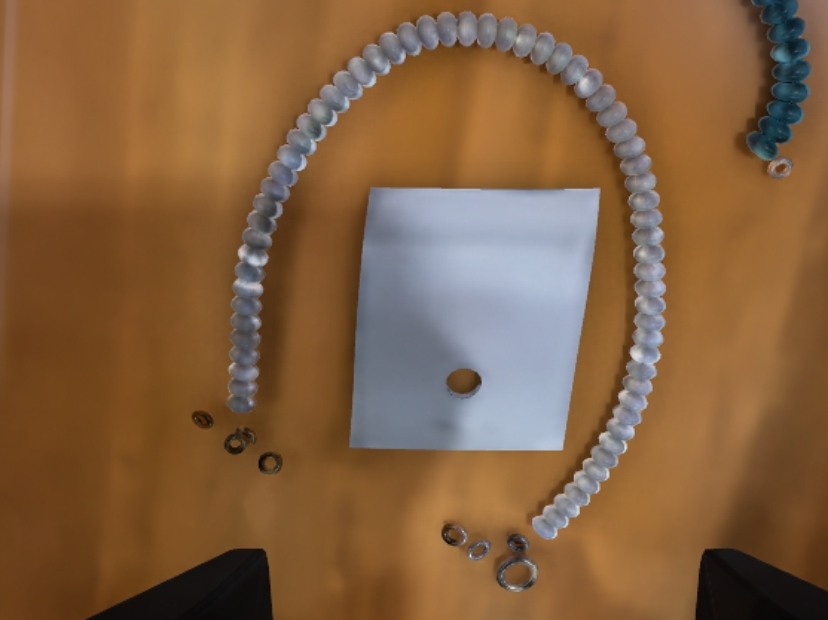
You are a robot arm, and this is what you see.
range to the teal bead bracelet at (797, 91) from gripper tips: 0.077 m.
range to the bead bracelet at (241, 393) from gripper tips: 0.066 m.
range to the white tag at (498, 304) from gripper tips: 0.058 m.
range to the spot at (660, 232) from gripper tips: 0.066 m.
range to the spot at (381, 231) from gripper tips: 0.062 m.
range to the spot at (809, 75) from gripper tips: 0.080 m.
